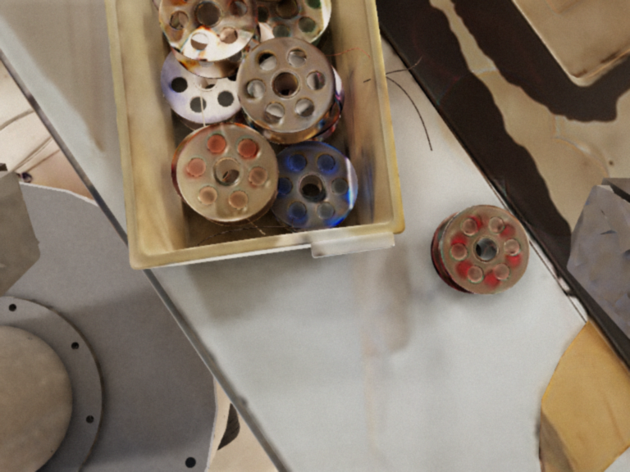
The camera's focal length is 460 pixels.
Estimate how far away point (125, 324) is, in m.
0.56
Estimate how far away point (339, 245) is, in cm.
10.2
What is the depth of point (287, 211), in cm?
12.9
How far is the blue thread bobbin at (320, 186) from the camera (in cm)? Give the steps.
Actual span ≈ 2.2 cm
Edge pixels: (279, 181), (357, 191)
Span in the image = √((357 − 279)² + (191 − 181)²) = 79 px
Depth = focal length × actual span ÷ span in the image = 460 × 2.2 ÷ 79 = 12.8 cm
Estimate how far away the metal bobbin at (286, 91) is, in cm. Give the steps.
Actual span ≈ 2.8 cm
Edge pixels: (286, 37), (286, 144)
Span in the image = 144 − 37 = 107 px
Depth = focal length × actual span ÷ span in the image = 460 × 2.8 ÷ 107 = 12.0 cm
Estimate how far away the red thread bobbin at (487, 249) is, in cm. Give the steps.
Actual span ≈ 2.8 cm
Edge pixels: (430, 249), (529, 249)
Span in the image = 529 − 430 = 99 px
Depth = focal length × actual span ÷ span in the image = 460 × 2.8 ÷ 99 = 13.0 cm
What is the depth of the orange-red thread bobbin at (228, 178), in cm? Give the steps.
Actual span ≈ 2.8 cm
Edge pixels: (228, 122), (228, 225)
Span in the image = 225 − 122 = 103 px
Depth = focal length × actual span ÷ span in the image = 460 × 2.8 ÷ 103 = 12.5 cm
